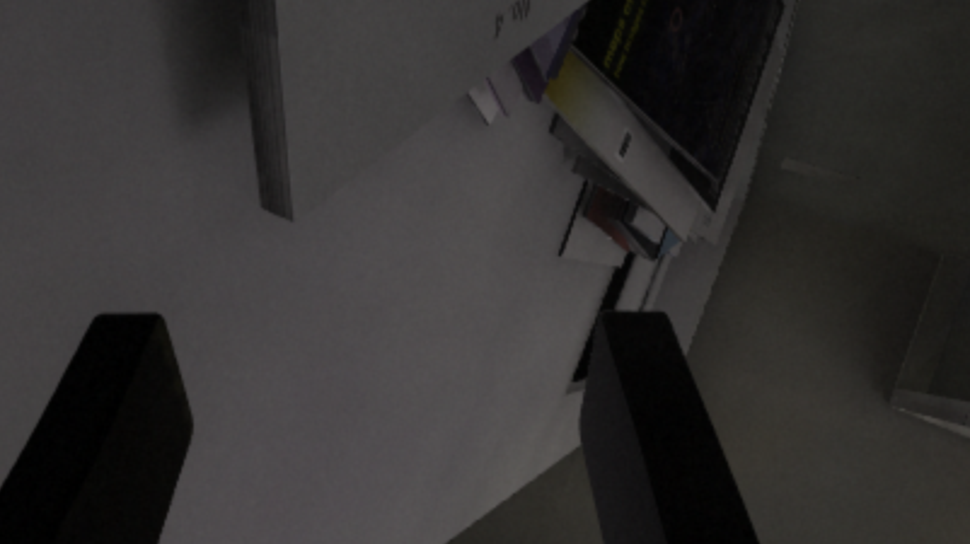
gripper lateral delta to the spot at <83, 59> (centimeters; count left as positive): 7.0
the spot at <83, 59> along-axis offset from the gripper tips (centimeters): 8.3
